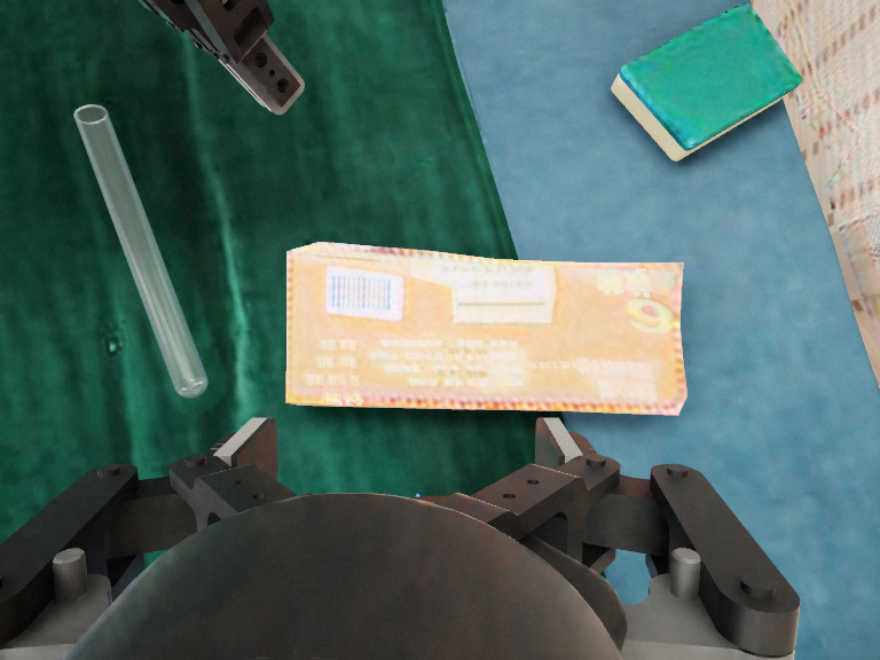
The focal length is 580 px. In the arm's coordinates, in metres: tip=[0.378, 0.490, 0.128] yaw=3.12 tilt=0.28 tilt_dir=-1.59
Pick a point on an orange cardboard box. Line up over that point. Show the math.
Orange cardboard box: at (380, 303)
Spot straight below the gripper: (422, 422)
Error right in the picture ~ -0.021 m
Error up in the picture ~ 0.068 m
Picture right, in the arm's axes = (cos(yaw), sin(yaw)) = (cos(3.12), sin(3.12)) = (-1.000, 0.022)
Picture up, in the arm's axes = (-sin(yaw), cos(yaw)) = (-0.022, -1.000)
Move = error right * picture right + error up * picture up = -0.021 * (-1.000, 0.022) + 0.068 * (-0.022, -1.000) = (0.020, -0.068) m
Goal = tip + move = (0.378, 0.490) + (0.020, -0.068) = (0.398, 0.422) m
Distance to move = sqrt(0.020**2 + (-0.068)**2) = 0.071 m
Lined up already (within 0.02 m)? 0.071 >= 0.02, so no
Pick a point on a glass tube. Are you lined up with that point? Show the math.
Glass tube: at (127, 212)
Spot straight below the gripper: (422, 422)
Error right in the picture ~ -0.181 m
Error up in the picture ~ 0.127 m
Picture right, in the arm's axes = (cos(yaw), sin(yaw)) = (cos(3.12), sin(3.12)) = (-1.000, 0.022)
Picture up, in the arm's axes = (-sin(yaw), cos(yaw)) = (-0.022, -1.000)
Move = error right * picture right + error up * picture up = -0.181 * (-1.000, 0.022) + 0.127 * (-0.022, -1.000) = (0.178, -0.131) m
Goal = tip + move = (0.378, 0.490) + (0.178, -0.131) = (0.556, 0.359) m
Distance to move = sqrt(0.178**2 + (-0.131)**2) = 0.221 m
Lined up (within 0.02 m)? 0.221 >= 0.02, so no
